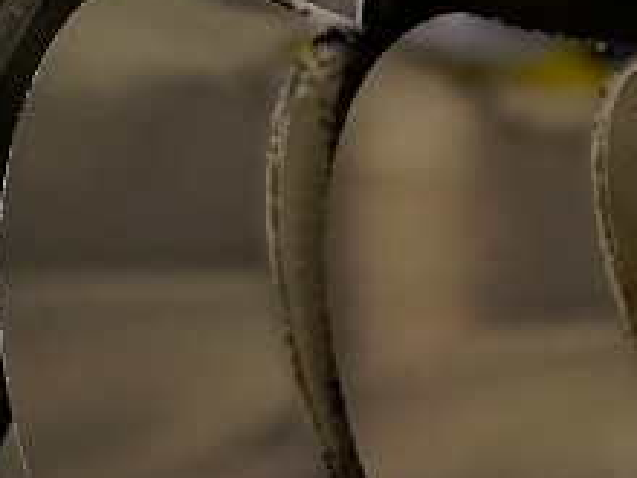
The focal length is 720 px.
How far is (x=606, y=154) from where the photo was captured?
0.098 m

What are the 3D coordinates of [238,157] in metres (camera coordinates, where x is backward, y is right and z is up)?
(-0.091, -0.010, 0.010)

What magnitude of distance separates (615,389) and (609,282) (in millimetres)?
12

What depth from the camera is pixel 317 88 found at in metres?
0.106

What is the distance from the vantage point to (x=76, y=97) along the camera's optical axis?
0.091m

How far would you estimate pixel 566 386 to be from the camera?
88mm

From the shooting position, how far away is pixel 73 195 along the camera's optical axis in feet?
0.282

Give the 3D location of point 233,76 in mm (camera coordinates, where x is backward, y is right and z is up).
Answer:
(-97, -12, 22)

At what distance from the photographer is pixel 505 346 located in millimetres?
90

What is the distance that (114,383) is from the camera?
0.272 feet

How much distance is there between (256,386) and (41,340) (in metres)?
0.025

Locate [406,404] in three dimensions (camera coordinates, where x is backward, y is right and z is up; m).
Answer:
(-0.091, 0.011, -0.020)

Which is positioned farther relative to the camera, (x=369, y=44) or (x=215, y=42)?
(x=369, y=44)

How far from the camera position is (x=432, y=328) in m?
0.092

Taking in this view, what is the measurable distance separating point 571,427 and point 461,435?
1.2cm

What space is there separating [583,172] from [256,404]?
0.051 m

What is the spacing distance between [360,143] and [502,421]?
0.137 ft

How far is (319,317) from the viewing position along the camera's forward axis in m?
0.094

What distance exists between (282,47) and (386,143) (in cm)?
2.1

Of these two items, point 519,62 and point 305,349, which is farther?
point 519,62
